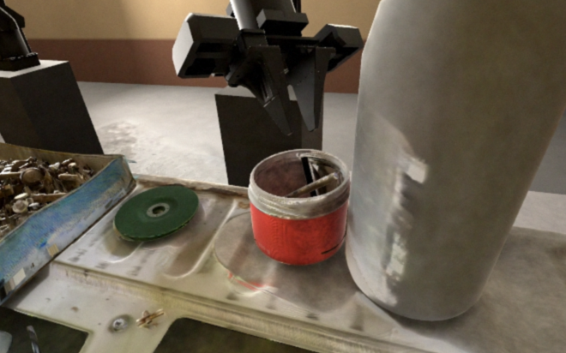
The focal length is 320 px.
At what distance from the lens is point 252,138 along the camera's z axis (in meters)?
0.505

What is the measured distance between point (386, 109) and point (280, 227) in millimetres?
148

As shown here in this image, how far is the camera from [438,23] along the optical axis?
0.157m

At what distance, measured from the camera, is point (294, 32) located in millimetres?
303

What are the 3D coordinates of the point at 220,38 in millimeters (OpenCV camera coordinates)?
(-47, -104, 235)

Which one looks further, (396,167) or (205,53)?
(205,53)

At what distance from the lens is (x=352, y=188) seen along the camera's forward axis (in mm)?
258

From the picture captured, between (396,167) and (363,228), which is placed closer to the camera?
(396,167)

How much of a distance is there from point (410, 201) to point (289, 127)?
0.122 metres

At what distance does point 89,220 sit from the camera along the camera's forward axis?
380 millimetres

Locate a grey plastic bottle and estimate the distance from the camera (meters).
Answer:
[464,145], 0.175 meters

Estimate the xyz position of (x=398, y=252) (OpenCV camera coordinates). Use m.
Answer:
(0.083, 0.055, 0.232)

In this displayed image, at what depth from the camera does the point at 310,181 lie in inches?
13.80

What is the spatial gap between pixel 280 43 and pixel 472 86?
0.184 metres

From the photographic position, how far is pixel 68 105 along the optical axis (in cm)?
75.5

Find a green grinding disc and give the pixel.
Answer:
(136, 212)

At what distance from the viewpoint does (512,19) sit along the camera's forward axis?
0.146m

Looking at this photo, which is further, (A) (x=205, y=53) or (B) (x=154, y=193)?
(B) (x=154, y=193)

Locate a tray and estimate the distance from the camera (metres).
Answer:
(112, 178), 0.414 metres

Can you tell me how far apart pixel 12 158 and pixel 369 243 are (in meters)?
0.572
